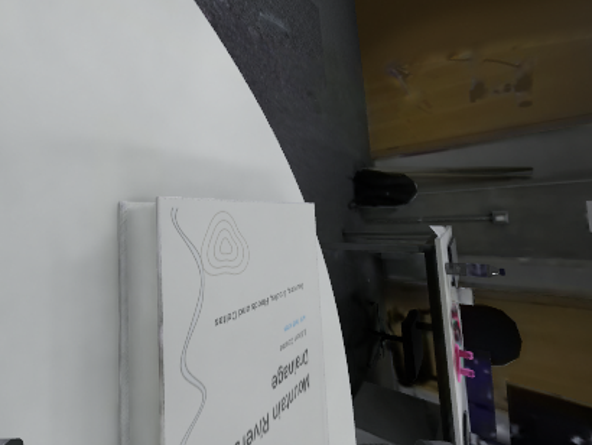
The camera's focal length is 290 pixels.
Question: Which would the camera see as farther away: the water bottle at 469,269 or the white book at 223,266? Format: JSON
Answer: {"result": "water bottle"}

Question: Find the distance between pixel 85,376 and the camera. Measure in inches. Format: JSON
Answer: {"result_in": 5.2}

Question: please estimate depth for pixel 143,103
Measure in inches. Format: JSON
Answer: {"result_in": 6.4}

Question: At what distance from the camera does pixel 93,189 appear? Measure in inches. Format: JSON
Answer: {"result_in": 5.3}

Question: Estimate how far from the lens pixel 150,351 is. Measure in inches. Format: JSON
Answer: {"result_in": 5.6}

